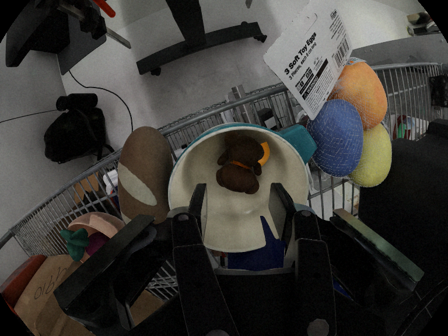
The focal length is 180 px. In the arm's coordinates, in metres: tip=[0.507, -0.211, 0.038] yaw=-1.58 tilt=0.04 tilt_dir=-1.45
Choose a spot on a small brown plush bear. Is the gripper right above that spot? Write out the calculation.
Small brown plush bear: at (247, 148)
Spot straight below the gripper: (233, 172)
Offset right in the picture ~ 0.013 m
Offset up in the picture ~ 0.023 m
Picture right, in the arm's axes = (cos(yaw), sin(yaw)) = (cos(-1.58), sin(-1.58)) = (-0.009, -1.000)
Picture up, in the arm's axes = (-sin(yaw), cos(yaw)) = (1.000, -0.009)
Move = offset right * picture right + offset up * picture up = 0.013 * (-0.009, -1.000) + 0.023 * (1.000, -0.009) = (0.023, -0.013) m
Target = tip + move = (0.507, -0.211) + (0.023, -0.013) = (0.530, -0.224) m
Distance to move = sqrt(0.023**2 + (-0.013)**2) = 0.026 m
Lined up (within 0.02 m)? 0.026 >= 0.02, so no
